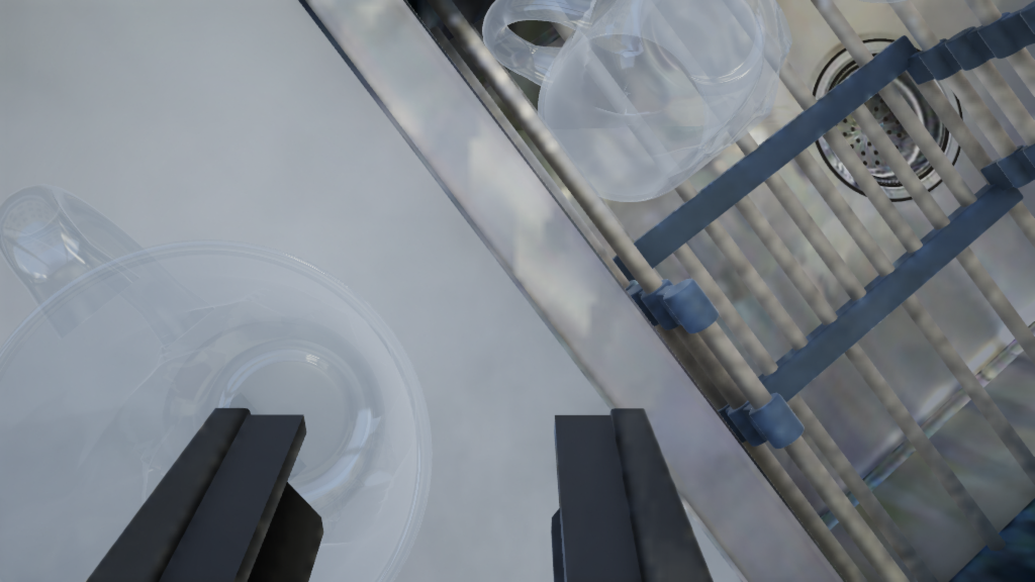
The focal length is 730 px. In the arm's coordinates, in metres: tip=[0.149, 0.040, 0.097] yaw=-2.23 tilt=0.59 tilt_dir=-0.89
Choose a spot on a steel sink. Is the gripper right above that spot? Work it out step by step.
Steel sink: pixel (459, 113)
Where the gripper would land: (428, 452)
Gap right in the image ~ 0.011 m
Gap up in the image ~ 0.089 m
Image right, in the arm's axes = (cos(yaw), sin(yaw)) = (cos(-2.23), sin(-2.23)) = (-0.612, -0.790)
Image up, in the arm's axes = (-sin(yaw), cos(yaw)) = (0.790, -0.612)
Move = gap right * image right + gap up * image up = 0.011 * (-0.612, -0.790) + 0.089 * (0.790, -0.612) = (0.064, -0.063) m
New position = tip + move = (0.149, 0.040) + (0.064, -0.063) = (0.213, -0.023) m
Distance to move = sqrt(0.064**2 + (-0.063)**2) = 0.090 m
Lined up (within 0.02 m)? 0.090 >= 0.02, so no
